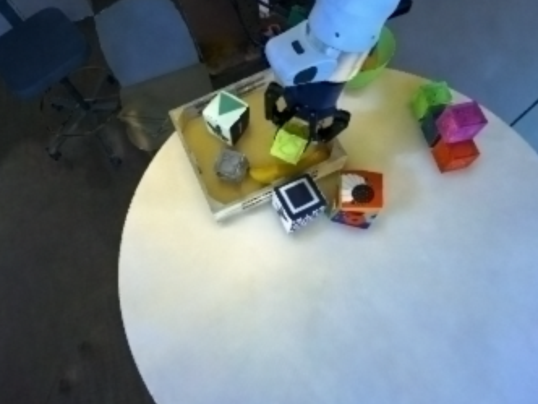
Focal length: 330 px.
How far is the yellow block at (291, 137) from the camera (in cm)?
61.0
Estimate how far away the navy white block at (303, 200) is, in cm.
63.2
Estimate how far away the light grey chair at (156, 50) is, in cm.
156.1
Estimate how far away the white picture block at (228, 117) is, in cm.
71.6
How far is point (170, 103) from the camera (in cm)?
163.4
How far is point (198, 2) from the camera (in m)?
0.998
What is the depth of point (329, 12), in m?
0.365
